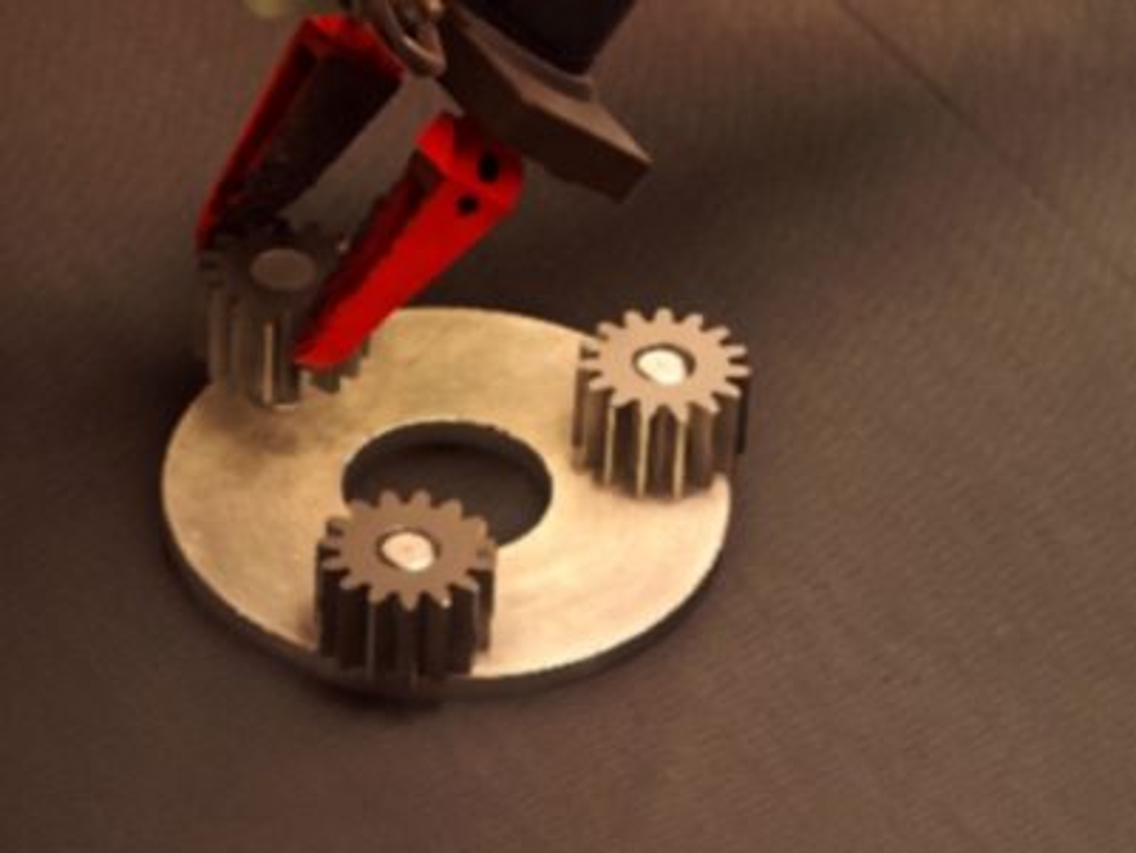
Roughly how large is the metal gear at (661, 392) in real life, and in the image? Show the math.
True size ≈ 4.4 cm
Endpoints: (661, 309), (661, 484)
Size in the image = 484 - 309 = 175 px
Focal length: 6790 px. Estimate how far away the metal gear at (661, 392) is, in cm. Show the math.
Depth = focal length * true size / size in the image = 6790 * 4.4 / 175 = 170.7 cm
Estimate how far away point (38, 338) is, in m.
1.687
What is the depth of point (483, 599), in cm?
158.8
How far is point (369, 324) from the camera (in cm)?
162.6
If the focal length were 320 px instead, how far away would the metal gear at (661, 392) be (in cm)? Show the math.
Depth = focal length * true size / size in the image = 320 * 4.4 / 175 = 8.0 cm
